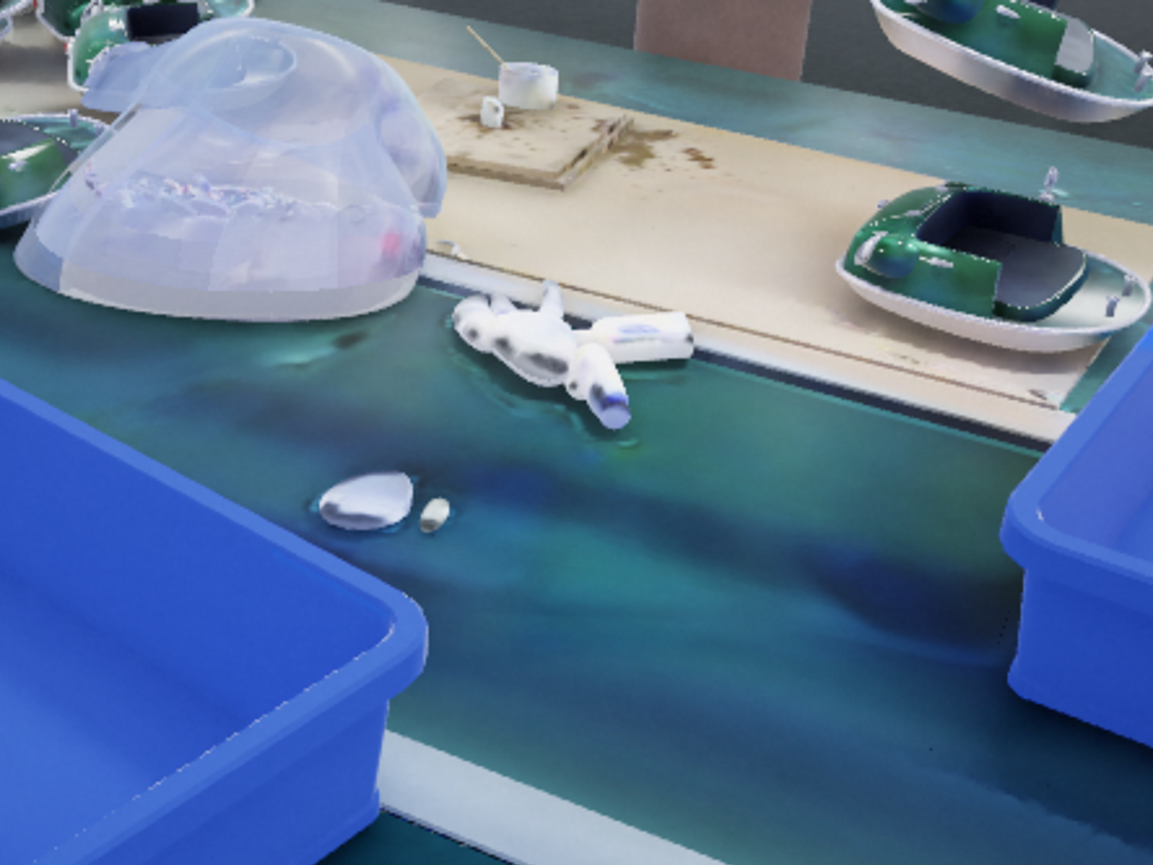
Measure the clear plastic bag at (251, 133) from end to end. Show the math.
Real size: about 18.3 cm
Edges: (205, 318), (280, 20)
Apparent size = sqrt((280 - 205)^2 + (318 - 20)^2) = 307 px
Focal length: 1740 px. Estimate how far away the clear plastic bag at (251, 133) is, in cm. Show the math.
Distance = focal length * real size / apparent size = 1740 * 18.3 / 307 = 103.7 cm
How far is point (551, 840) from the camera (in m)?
0.69
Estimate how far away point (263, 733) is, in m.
0.60
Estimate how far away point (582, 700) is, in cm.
78.1
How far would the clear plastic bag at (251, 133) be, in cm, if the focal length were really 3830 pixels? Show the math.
Distance = focal length * real size / apparent size = 3830 * 18.3 / 307 = 228.3 cm
